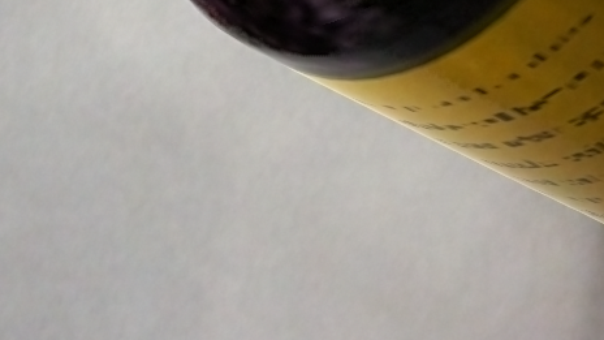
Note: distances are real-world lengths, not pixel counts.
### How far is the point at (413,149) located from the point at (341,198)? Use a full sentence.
Between the point at (413,149) and the point at (341,198), the distance is 1.7cm.

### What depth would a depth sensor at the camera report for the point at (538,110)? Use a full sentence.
Looking through the camera, the point at (538,110) is about 47.0cm away.

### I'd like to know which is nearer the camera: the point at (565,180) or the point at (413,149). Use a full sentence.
Comparing the point at (565,180) and the point at (413,149), the smaller distance from the camera belongs to the point at (565,180).

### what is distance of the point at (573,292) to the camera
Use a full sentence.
From the viewpoint of this photo, the point at (573,292) is 56.7cm away.

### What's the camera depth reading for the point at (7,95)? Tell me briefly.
Measured from the camera, the point at (7,95) is 68.1cm away.

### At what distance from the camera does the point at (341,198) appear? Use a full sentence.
The distance from the camera to the point at (341,198) is 60.8cm.

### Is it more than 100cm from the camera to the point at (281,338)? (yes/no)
No.

